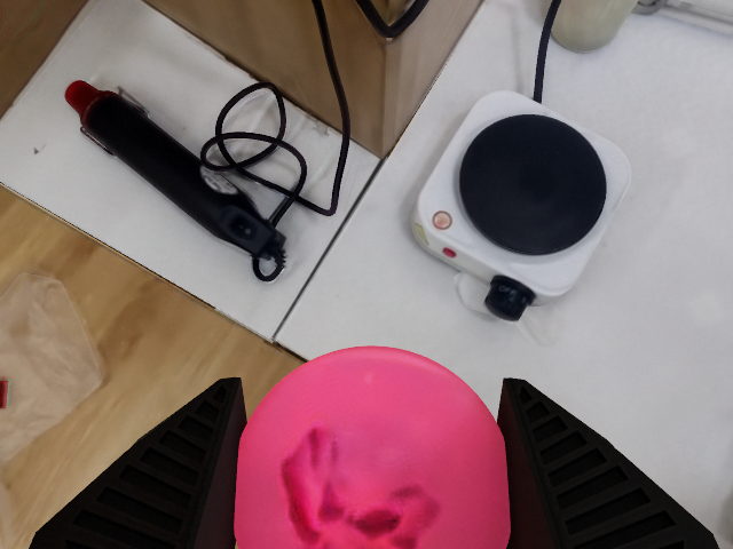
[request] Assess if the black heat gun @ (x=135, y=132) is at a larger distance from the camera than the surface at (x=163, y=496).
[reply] yes
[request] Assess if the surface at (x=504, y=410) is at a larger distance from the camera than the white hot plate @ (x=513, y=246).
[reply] no
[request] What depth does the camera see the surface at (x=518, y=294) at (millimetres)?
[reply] 435 millimetres
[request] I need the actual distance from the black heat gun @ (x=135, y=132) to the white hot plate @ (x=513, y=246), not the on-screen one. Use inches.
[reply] 11.8 inches
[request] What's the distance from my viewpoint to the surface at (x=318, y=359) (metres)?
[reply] 0.129 metres
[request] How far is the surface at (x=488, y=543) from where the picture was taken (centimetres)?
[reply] 12.0 centimetres
